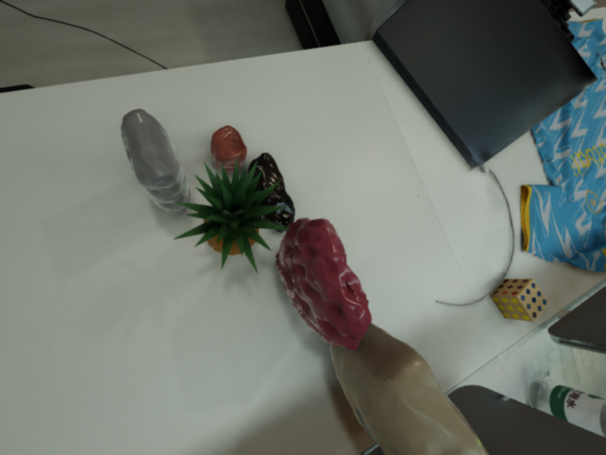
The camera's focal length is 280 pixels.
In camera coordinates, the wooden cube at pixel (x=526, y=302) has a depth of 515 mm.
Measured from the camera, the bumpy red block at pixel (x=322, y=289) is 276 mm away.
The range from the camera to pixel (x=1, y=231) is 367 mm.
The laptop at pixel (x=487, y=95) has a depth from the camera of 566 mm.
